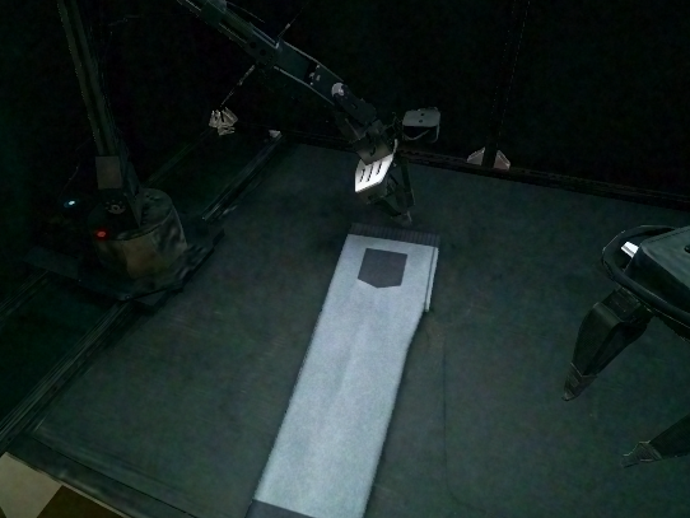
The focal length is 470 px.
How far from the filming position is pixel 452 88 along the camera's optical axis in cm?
84.9

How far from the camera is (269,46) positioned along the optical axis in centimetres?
56.7

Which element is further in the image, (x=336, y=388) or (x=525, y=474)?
(x=336, y=388)

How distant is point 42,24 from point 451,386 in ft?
2.551

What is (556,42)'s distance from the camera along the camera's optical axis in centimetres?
74.4

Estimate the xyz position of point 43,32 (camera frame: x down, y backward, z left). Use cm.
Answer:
(-34.1, -68.9, 45.4)

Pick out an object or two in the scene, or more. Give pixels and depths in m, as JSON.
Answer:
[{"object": "folded trousers", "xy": [302, 498], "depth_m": 0.486}]

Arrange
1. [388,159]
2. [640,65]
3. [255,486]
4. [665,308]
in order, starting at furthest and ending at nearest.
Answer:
[640,65] → [388,159] → [255,486] → [665,308]

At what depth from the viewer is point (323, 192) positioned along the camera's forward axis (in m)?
0.885

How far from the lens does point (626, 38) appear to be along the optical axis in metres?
0.709

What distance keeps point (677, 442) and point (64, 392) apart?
24.84 inches

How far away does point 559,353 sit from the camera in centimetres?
62.0

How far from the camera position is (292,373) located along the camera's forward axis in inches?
23.74

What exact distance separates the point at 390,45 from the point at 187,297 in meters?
0.556

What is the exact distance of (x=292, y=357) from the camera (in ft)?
2.038

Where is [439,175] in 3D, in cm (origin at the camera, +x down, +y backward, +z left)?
(-16.3, -92.0, -18.2)

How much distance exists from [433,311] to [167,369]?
368 millimetres

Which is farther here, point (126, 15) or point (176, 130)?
point (176, 130)
